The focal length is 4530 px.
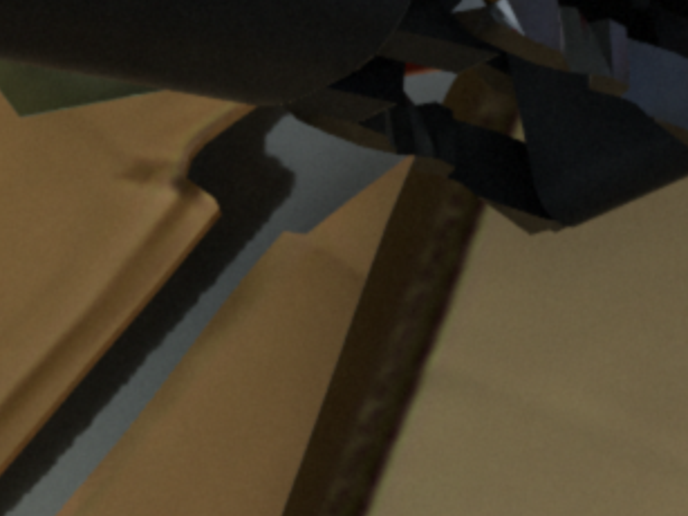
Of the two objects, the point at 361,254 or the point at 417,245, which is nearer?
the point at 417,245

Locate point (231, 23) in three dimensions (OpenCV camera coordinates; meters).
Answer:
(-0.013, -0.027, 0.515)

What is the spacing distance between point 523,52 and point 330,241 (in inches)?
6.57

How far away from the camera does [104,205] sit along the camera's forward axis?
0.71 meters

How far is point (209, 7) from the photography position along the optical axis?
0.51 m

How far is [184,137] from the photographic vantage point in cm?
70.9

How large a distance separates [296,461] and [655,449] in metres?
0.08

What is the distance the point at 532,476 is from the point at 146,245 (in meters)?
0.09

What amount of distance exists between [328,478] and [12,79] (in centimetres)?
7.4

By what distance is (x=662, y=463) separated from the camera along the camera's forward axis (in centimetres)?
64.9

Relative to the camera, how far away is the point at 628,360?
0.66 m

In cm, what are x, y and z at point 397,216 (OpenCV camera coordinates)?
(0.8, -0.6, 66.8)

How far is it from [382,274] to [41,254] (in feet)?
0.22

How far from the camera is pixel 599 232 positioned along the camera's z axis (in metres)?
0.66

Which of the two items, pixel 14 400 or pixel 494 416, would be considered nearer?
pixel 494 416

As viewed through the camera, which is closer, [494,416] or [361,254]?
[494,416]

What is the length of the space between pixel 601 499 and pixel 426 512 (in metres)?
0.03

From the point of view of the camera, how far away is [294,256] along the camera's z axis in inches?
28.02

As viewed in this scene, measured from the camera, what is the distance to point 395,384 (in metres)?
0.66

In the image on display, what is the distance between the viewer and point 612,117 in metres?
0.58

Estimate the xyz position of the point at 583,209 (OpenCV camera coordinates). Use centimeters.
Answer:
(3.1, -0.6, 58.5)
